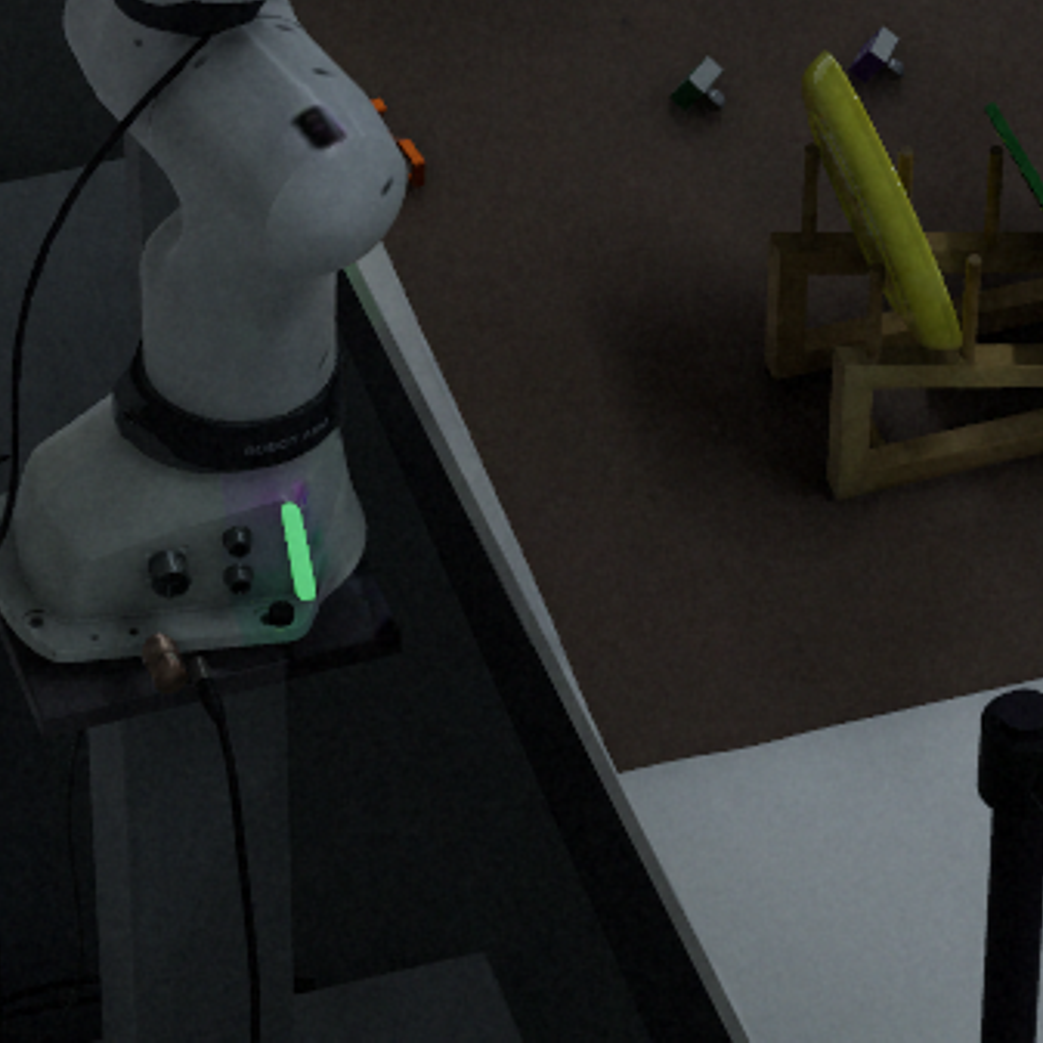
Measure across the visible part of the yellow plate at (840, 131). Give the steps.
Real span: about 17.5 cm
Opposite edges: (811, 65), (942, 349)
Span in pixels = sqrt((942 - 811)^2 + (349 - 65)^2) = 313 px
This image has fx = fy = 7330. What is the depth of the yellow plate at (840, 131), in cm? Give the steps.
Distance from the camera = focal length * real span / span in pixels = 7330 * 17.5 / 313 = 409.8 cm
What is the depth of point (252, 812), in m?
4.374
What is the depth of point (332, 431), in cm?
421.7
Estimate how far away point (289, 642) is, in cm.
424.9
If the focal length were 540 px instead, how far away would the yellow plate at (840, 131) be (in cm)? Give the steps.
Distance from the camera = focal length * real span / span in pixels = 540 * 17.5 / 313 = 30.2 cm
